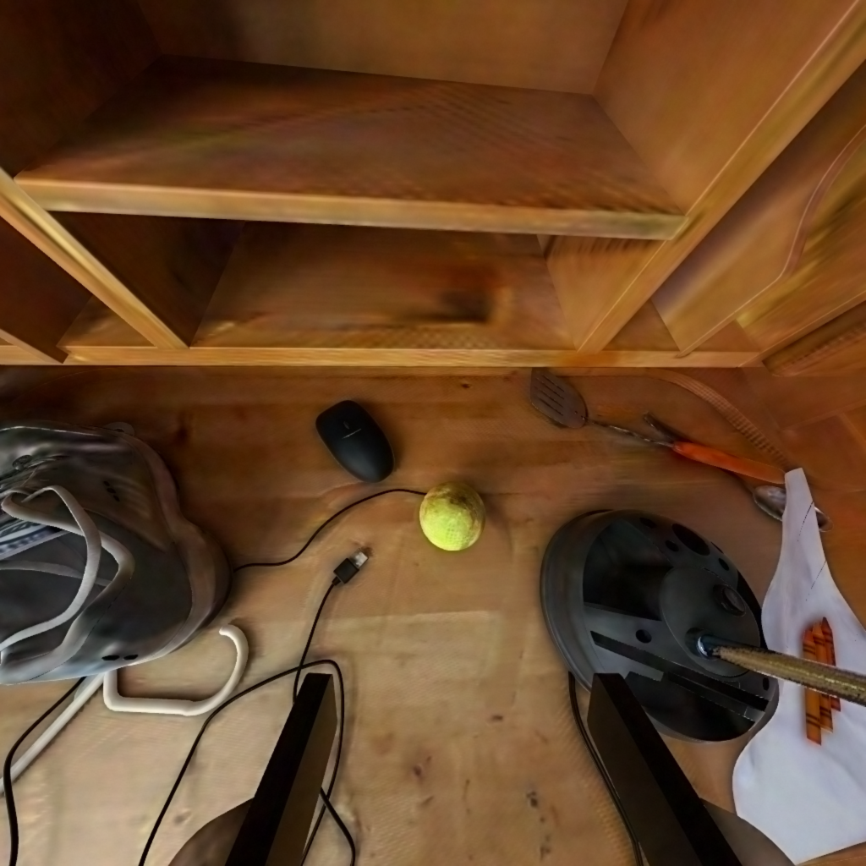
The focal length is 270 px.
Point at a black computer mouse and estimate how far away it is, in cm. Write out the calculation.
Location: (338, 424)
Opposite edges: (335, 459), (379, 426)
Apparent span = sqrt((379 - 335)**2 + (459 - 426)**2) = 55 px
True span ~ 5.9 cm
Distance from the camera = focal length * true span / apparent span = 270 * 5.9 / 55 = 29.0 cm
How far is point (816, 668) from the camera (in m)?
0.129
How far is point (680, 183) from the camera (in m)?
0.117
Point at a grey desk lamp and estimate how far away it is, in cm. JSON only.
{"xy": [712, 681], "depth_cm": 23.2}
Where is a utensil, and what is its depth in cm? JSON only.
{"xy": [764, 495], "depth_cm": 32.4}
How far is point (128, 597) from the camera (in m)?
0.168
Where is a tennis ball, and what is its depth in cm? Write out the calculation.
Location: (454, 508)
Opposite edges: (428, 491), (476, 539)
Apparent span = sqrt((476 - 428)**2 + (539 - 491)**2) = 68 px
True span ~ 6.0 cm
Distance from the camera = focal length * true span / apparent span = 270 * 6.0 / 68 = 23.8 cm
